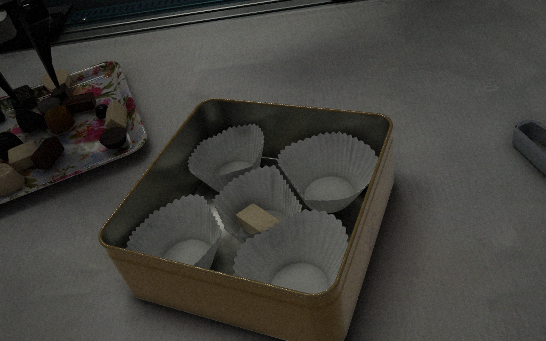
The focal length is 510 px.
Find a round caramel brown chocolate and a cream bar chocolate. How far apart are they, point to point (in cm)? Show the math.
Round caramel brown chocolate: at (59, 116), depth ≈ 55.6 cm
Cream bar chocolate: at (116, 120), depth ≈ 53.5 cm
Gap across the image ≈ 6.9 cm
Depth gap = 55.6 − 53.5 = 2.1 cm
Distance = √(gap across the image² + depth gap²) = √(6.9² + 2.1²) = 7.2 cm
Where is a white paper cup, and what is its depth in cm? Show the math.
Position in the image: (341, 172)
Edges: (296, 190), (364, 142)
Size in the image = √((364 − 296)² + (190 − 142)²) = 83 px
Physical size ≈ 6.9 cm
Distance from the camera = focal length × physical size / size in the image = 510 × 6.9 / 83 = 42.4 cm
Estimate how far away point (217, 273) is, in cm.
31.1
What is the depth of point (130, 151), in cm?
50.0
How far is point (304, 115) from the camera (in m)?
0.429
